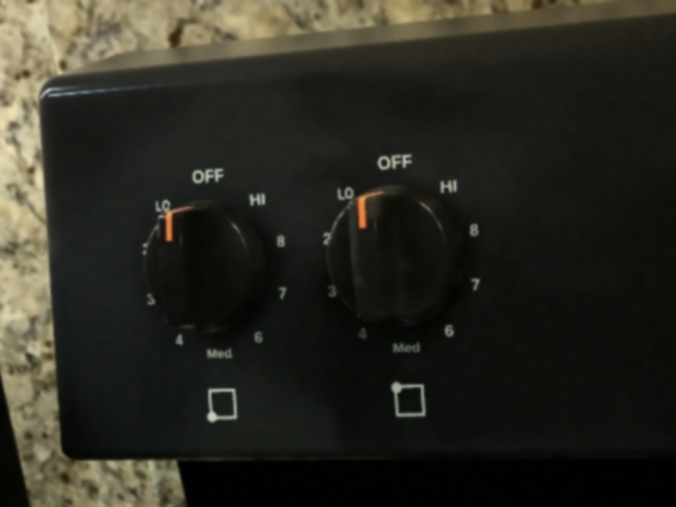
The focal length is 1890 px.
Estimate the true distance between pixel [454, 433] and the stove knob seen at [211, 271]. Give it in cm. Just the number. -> 10.3
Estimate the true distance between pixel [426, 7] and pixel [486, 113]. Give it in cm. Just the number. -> 9.8
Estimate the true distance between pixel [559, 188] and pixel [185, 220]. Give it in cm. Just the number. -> 13.1
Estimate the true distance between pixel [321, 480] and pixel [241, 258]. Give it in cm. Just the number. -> 12.8
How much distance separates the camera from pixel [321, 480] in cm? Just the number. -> 75.2
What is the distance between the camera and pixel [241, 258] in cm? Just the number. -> 66.4
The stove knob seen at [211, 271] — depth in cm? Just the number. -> 66.8
